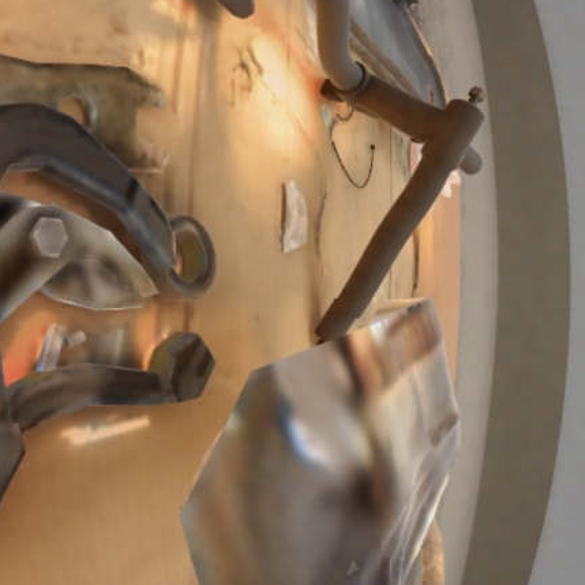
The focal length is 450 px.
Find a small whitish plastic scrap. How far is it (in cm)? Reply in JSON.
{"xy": [293, 216], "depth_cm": 30.0}
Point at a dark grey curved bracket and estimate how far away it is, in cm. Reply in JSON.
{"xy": [17, 150], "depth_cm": 11.5}
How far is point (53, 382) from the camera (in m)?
0.14
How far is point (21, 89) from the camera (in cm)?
12.4
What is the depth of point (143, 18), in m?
0.17
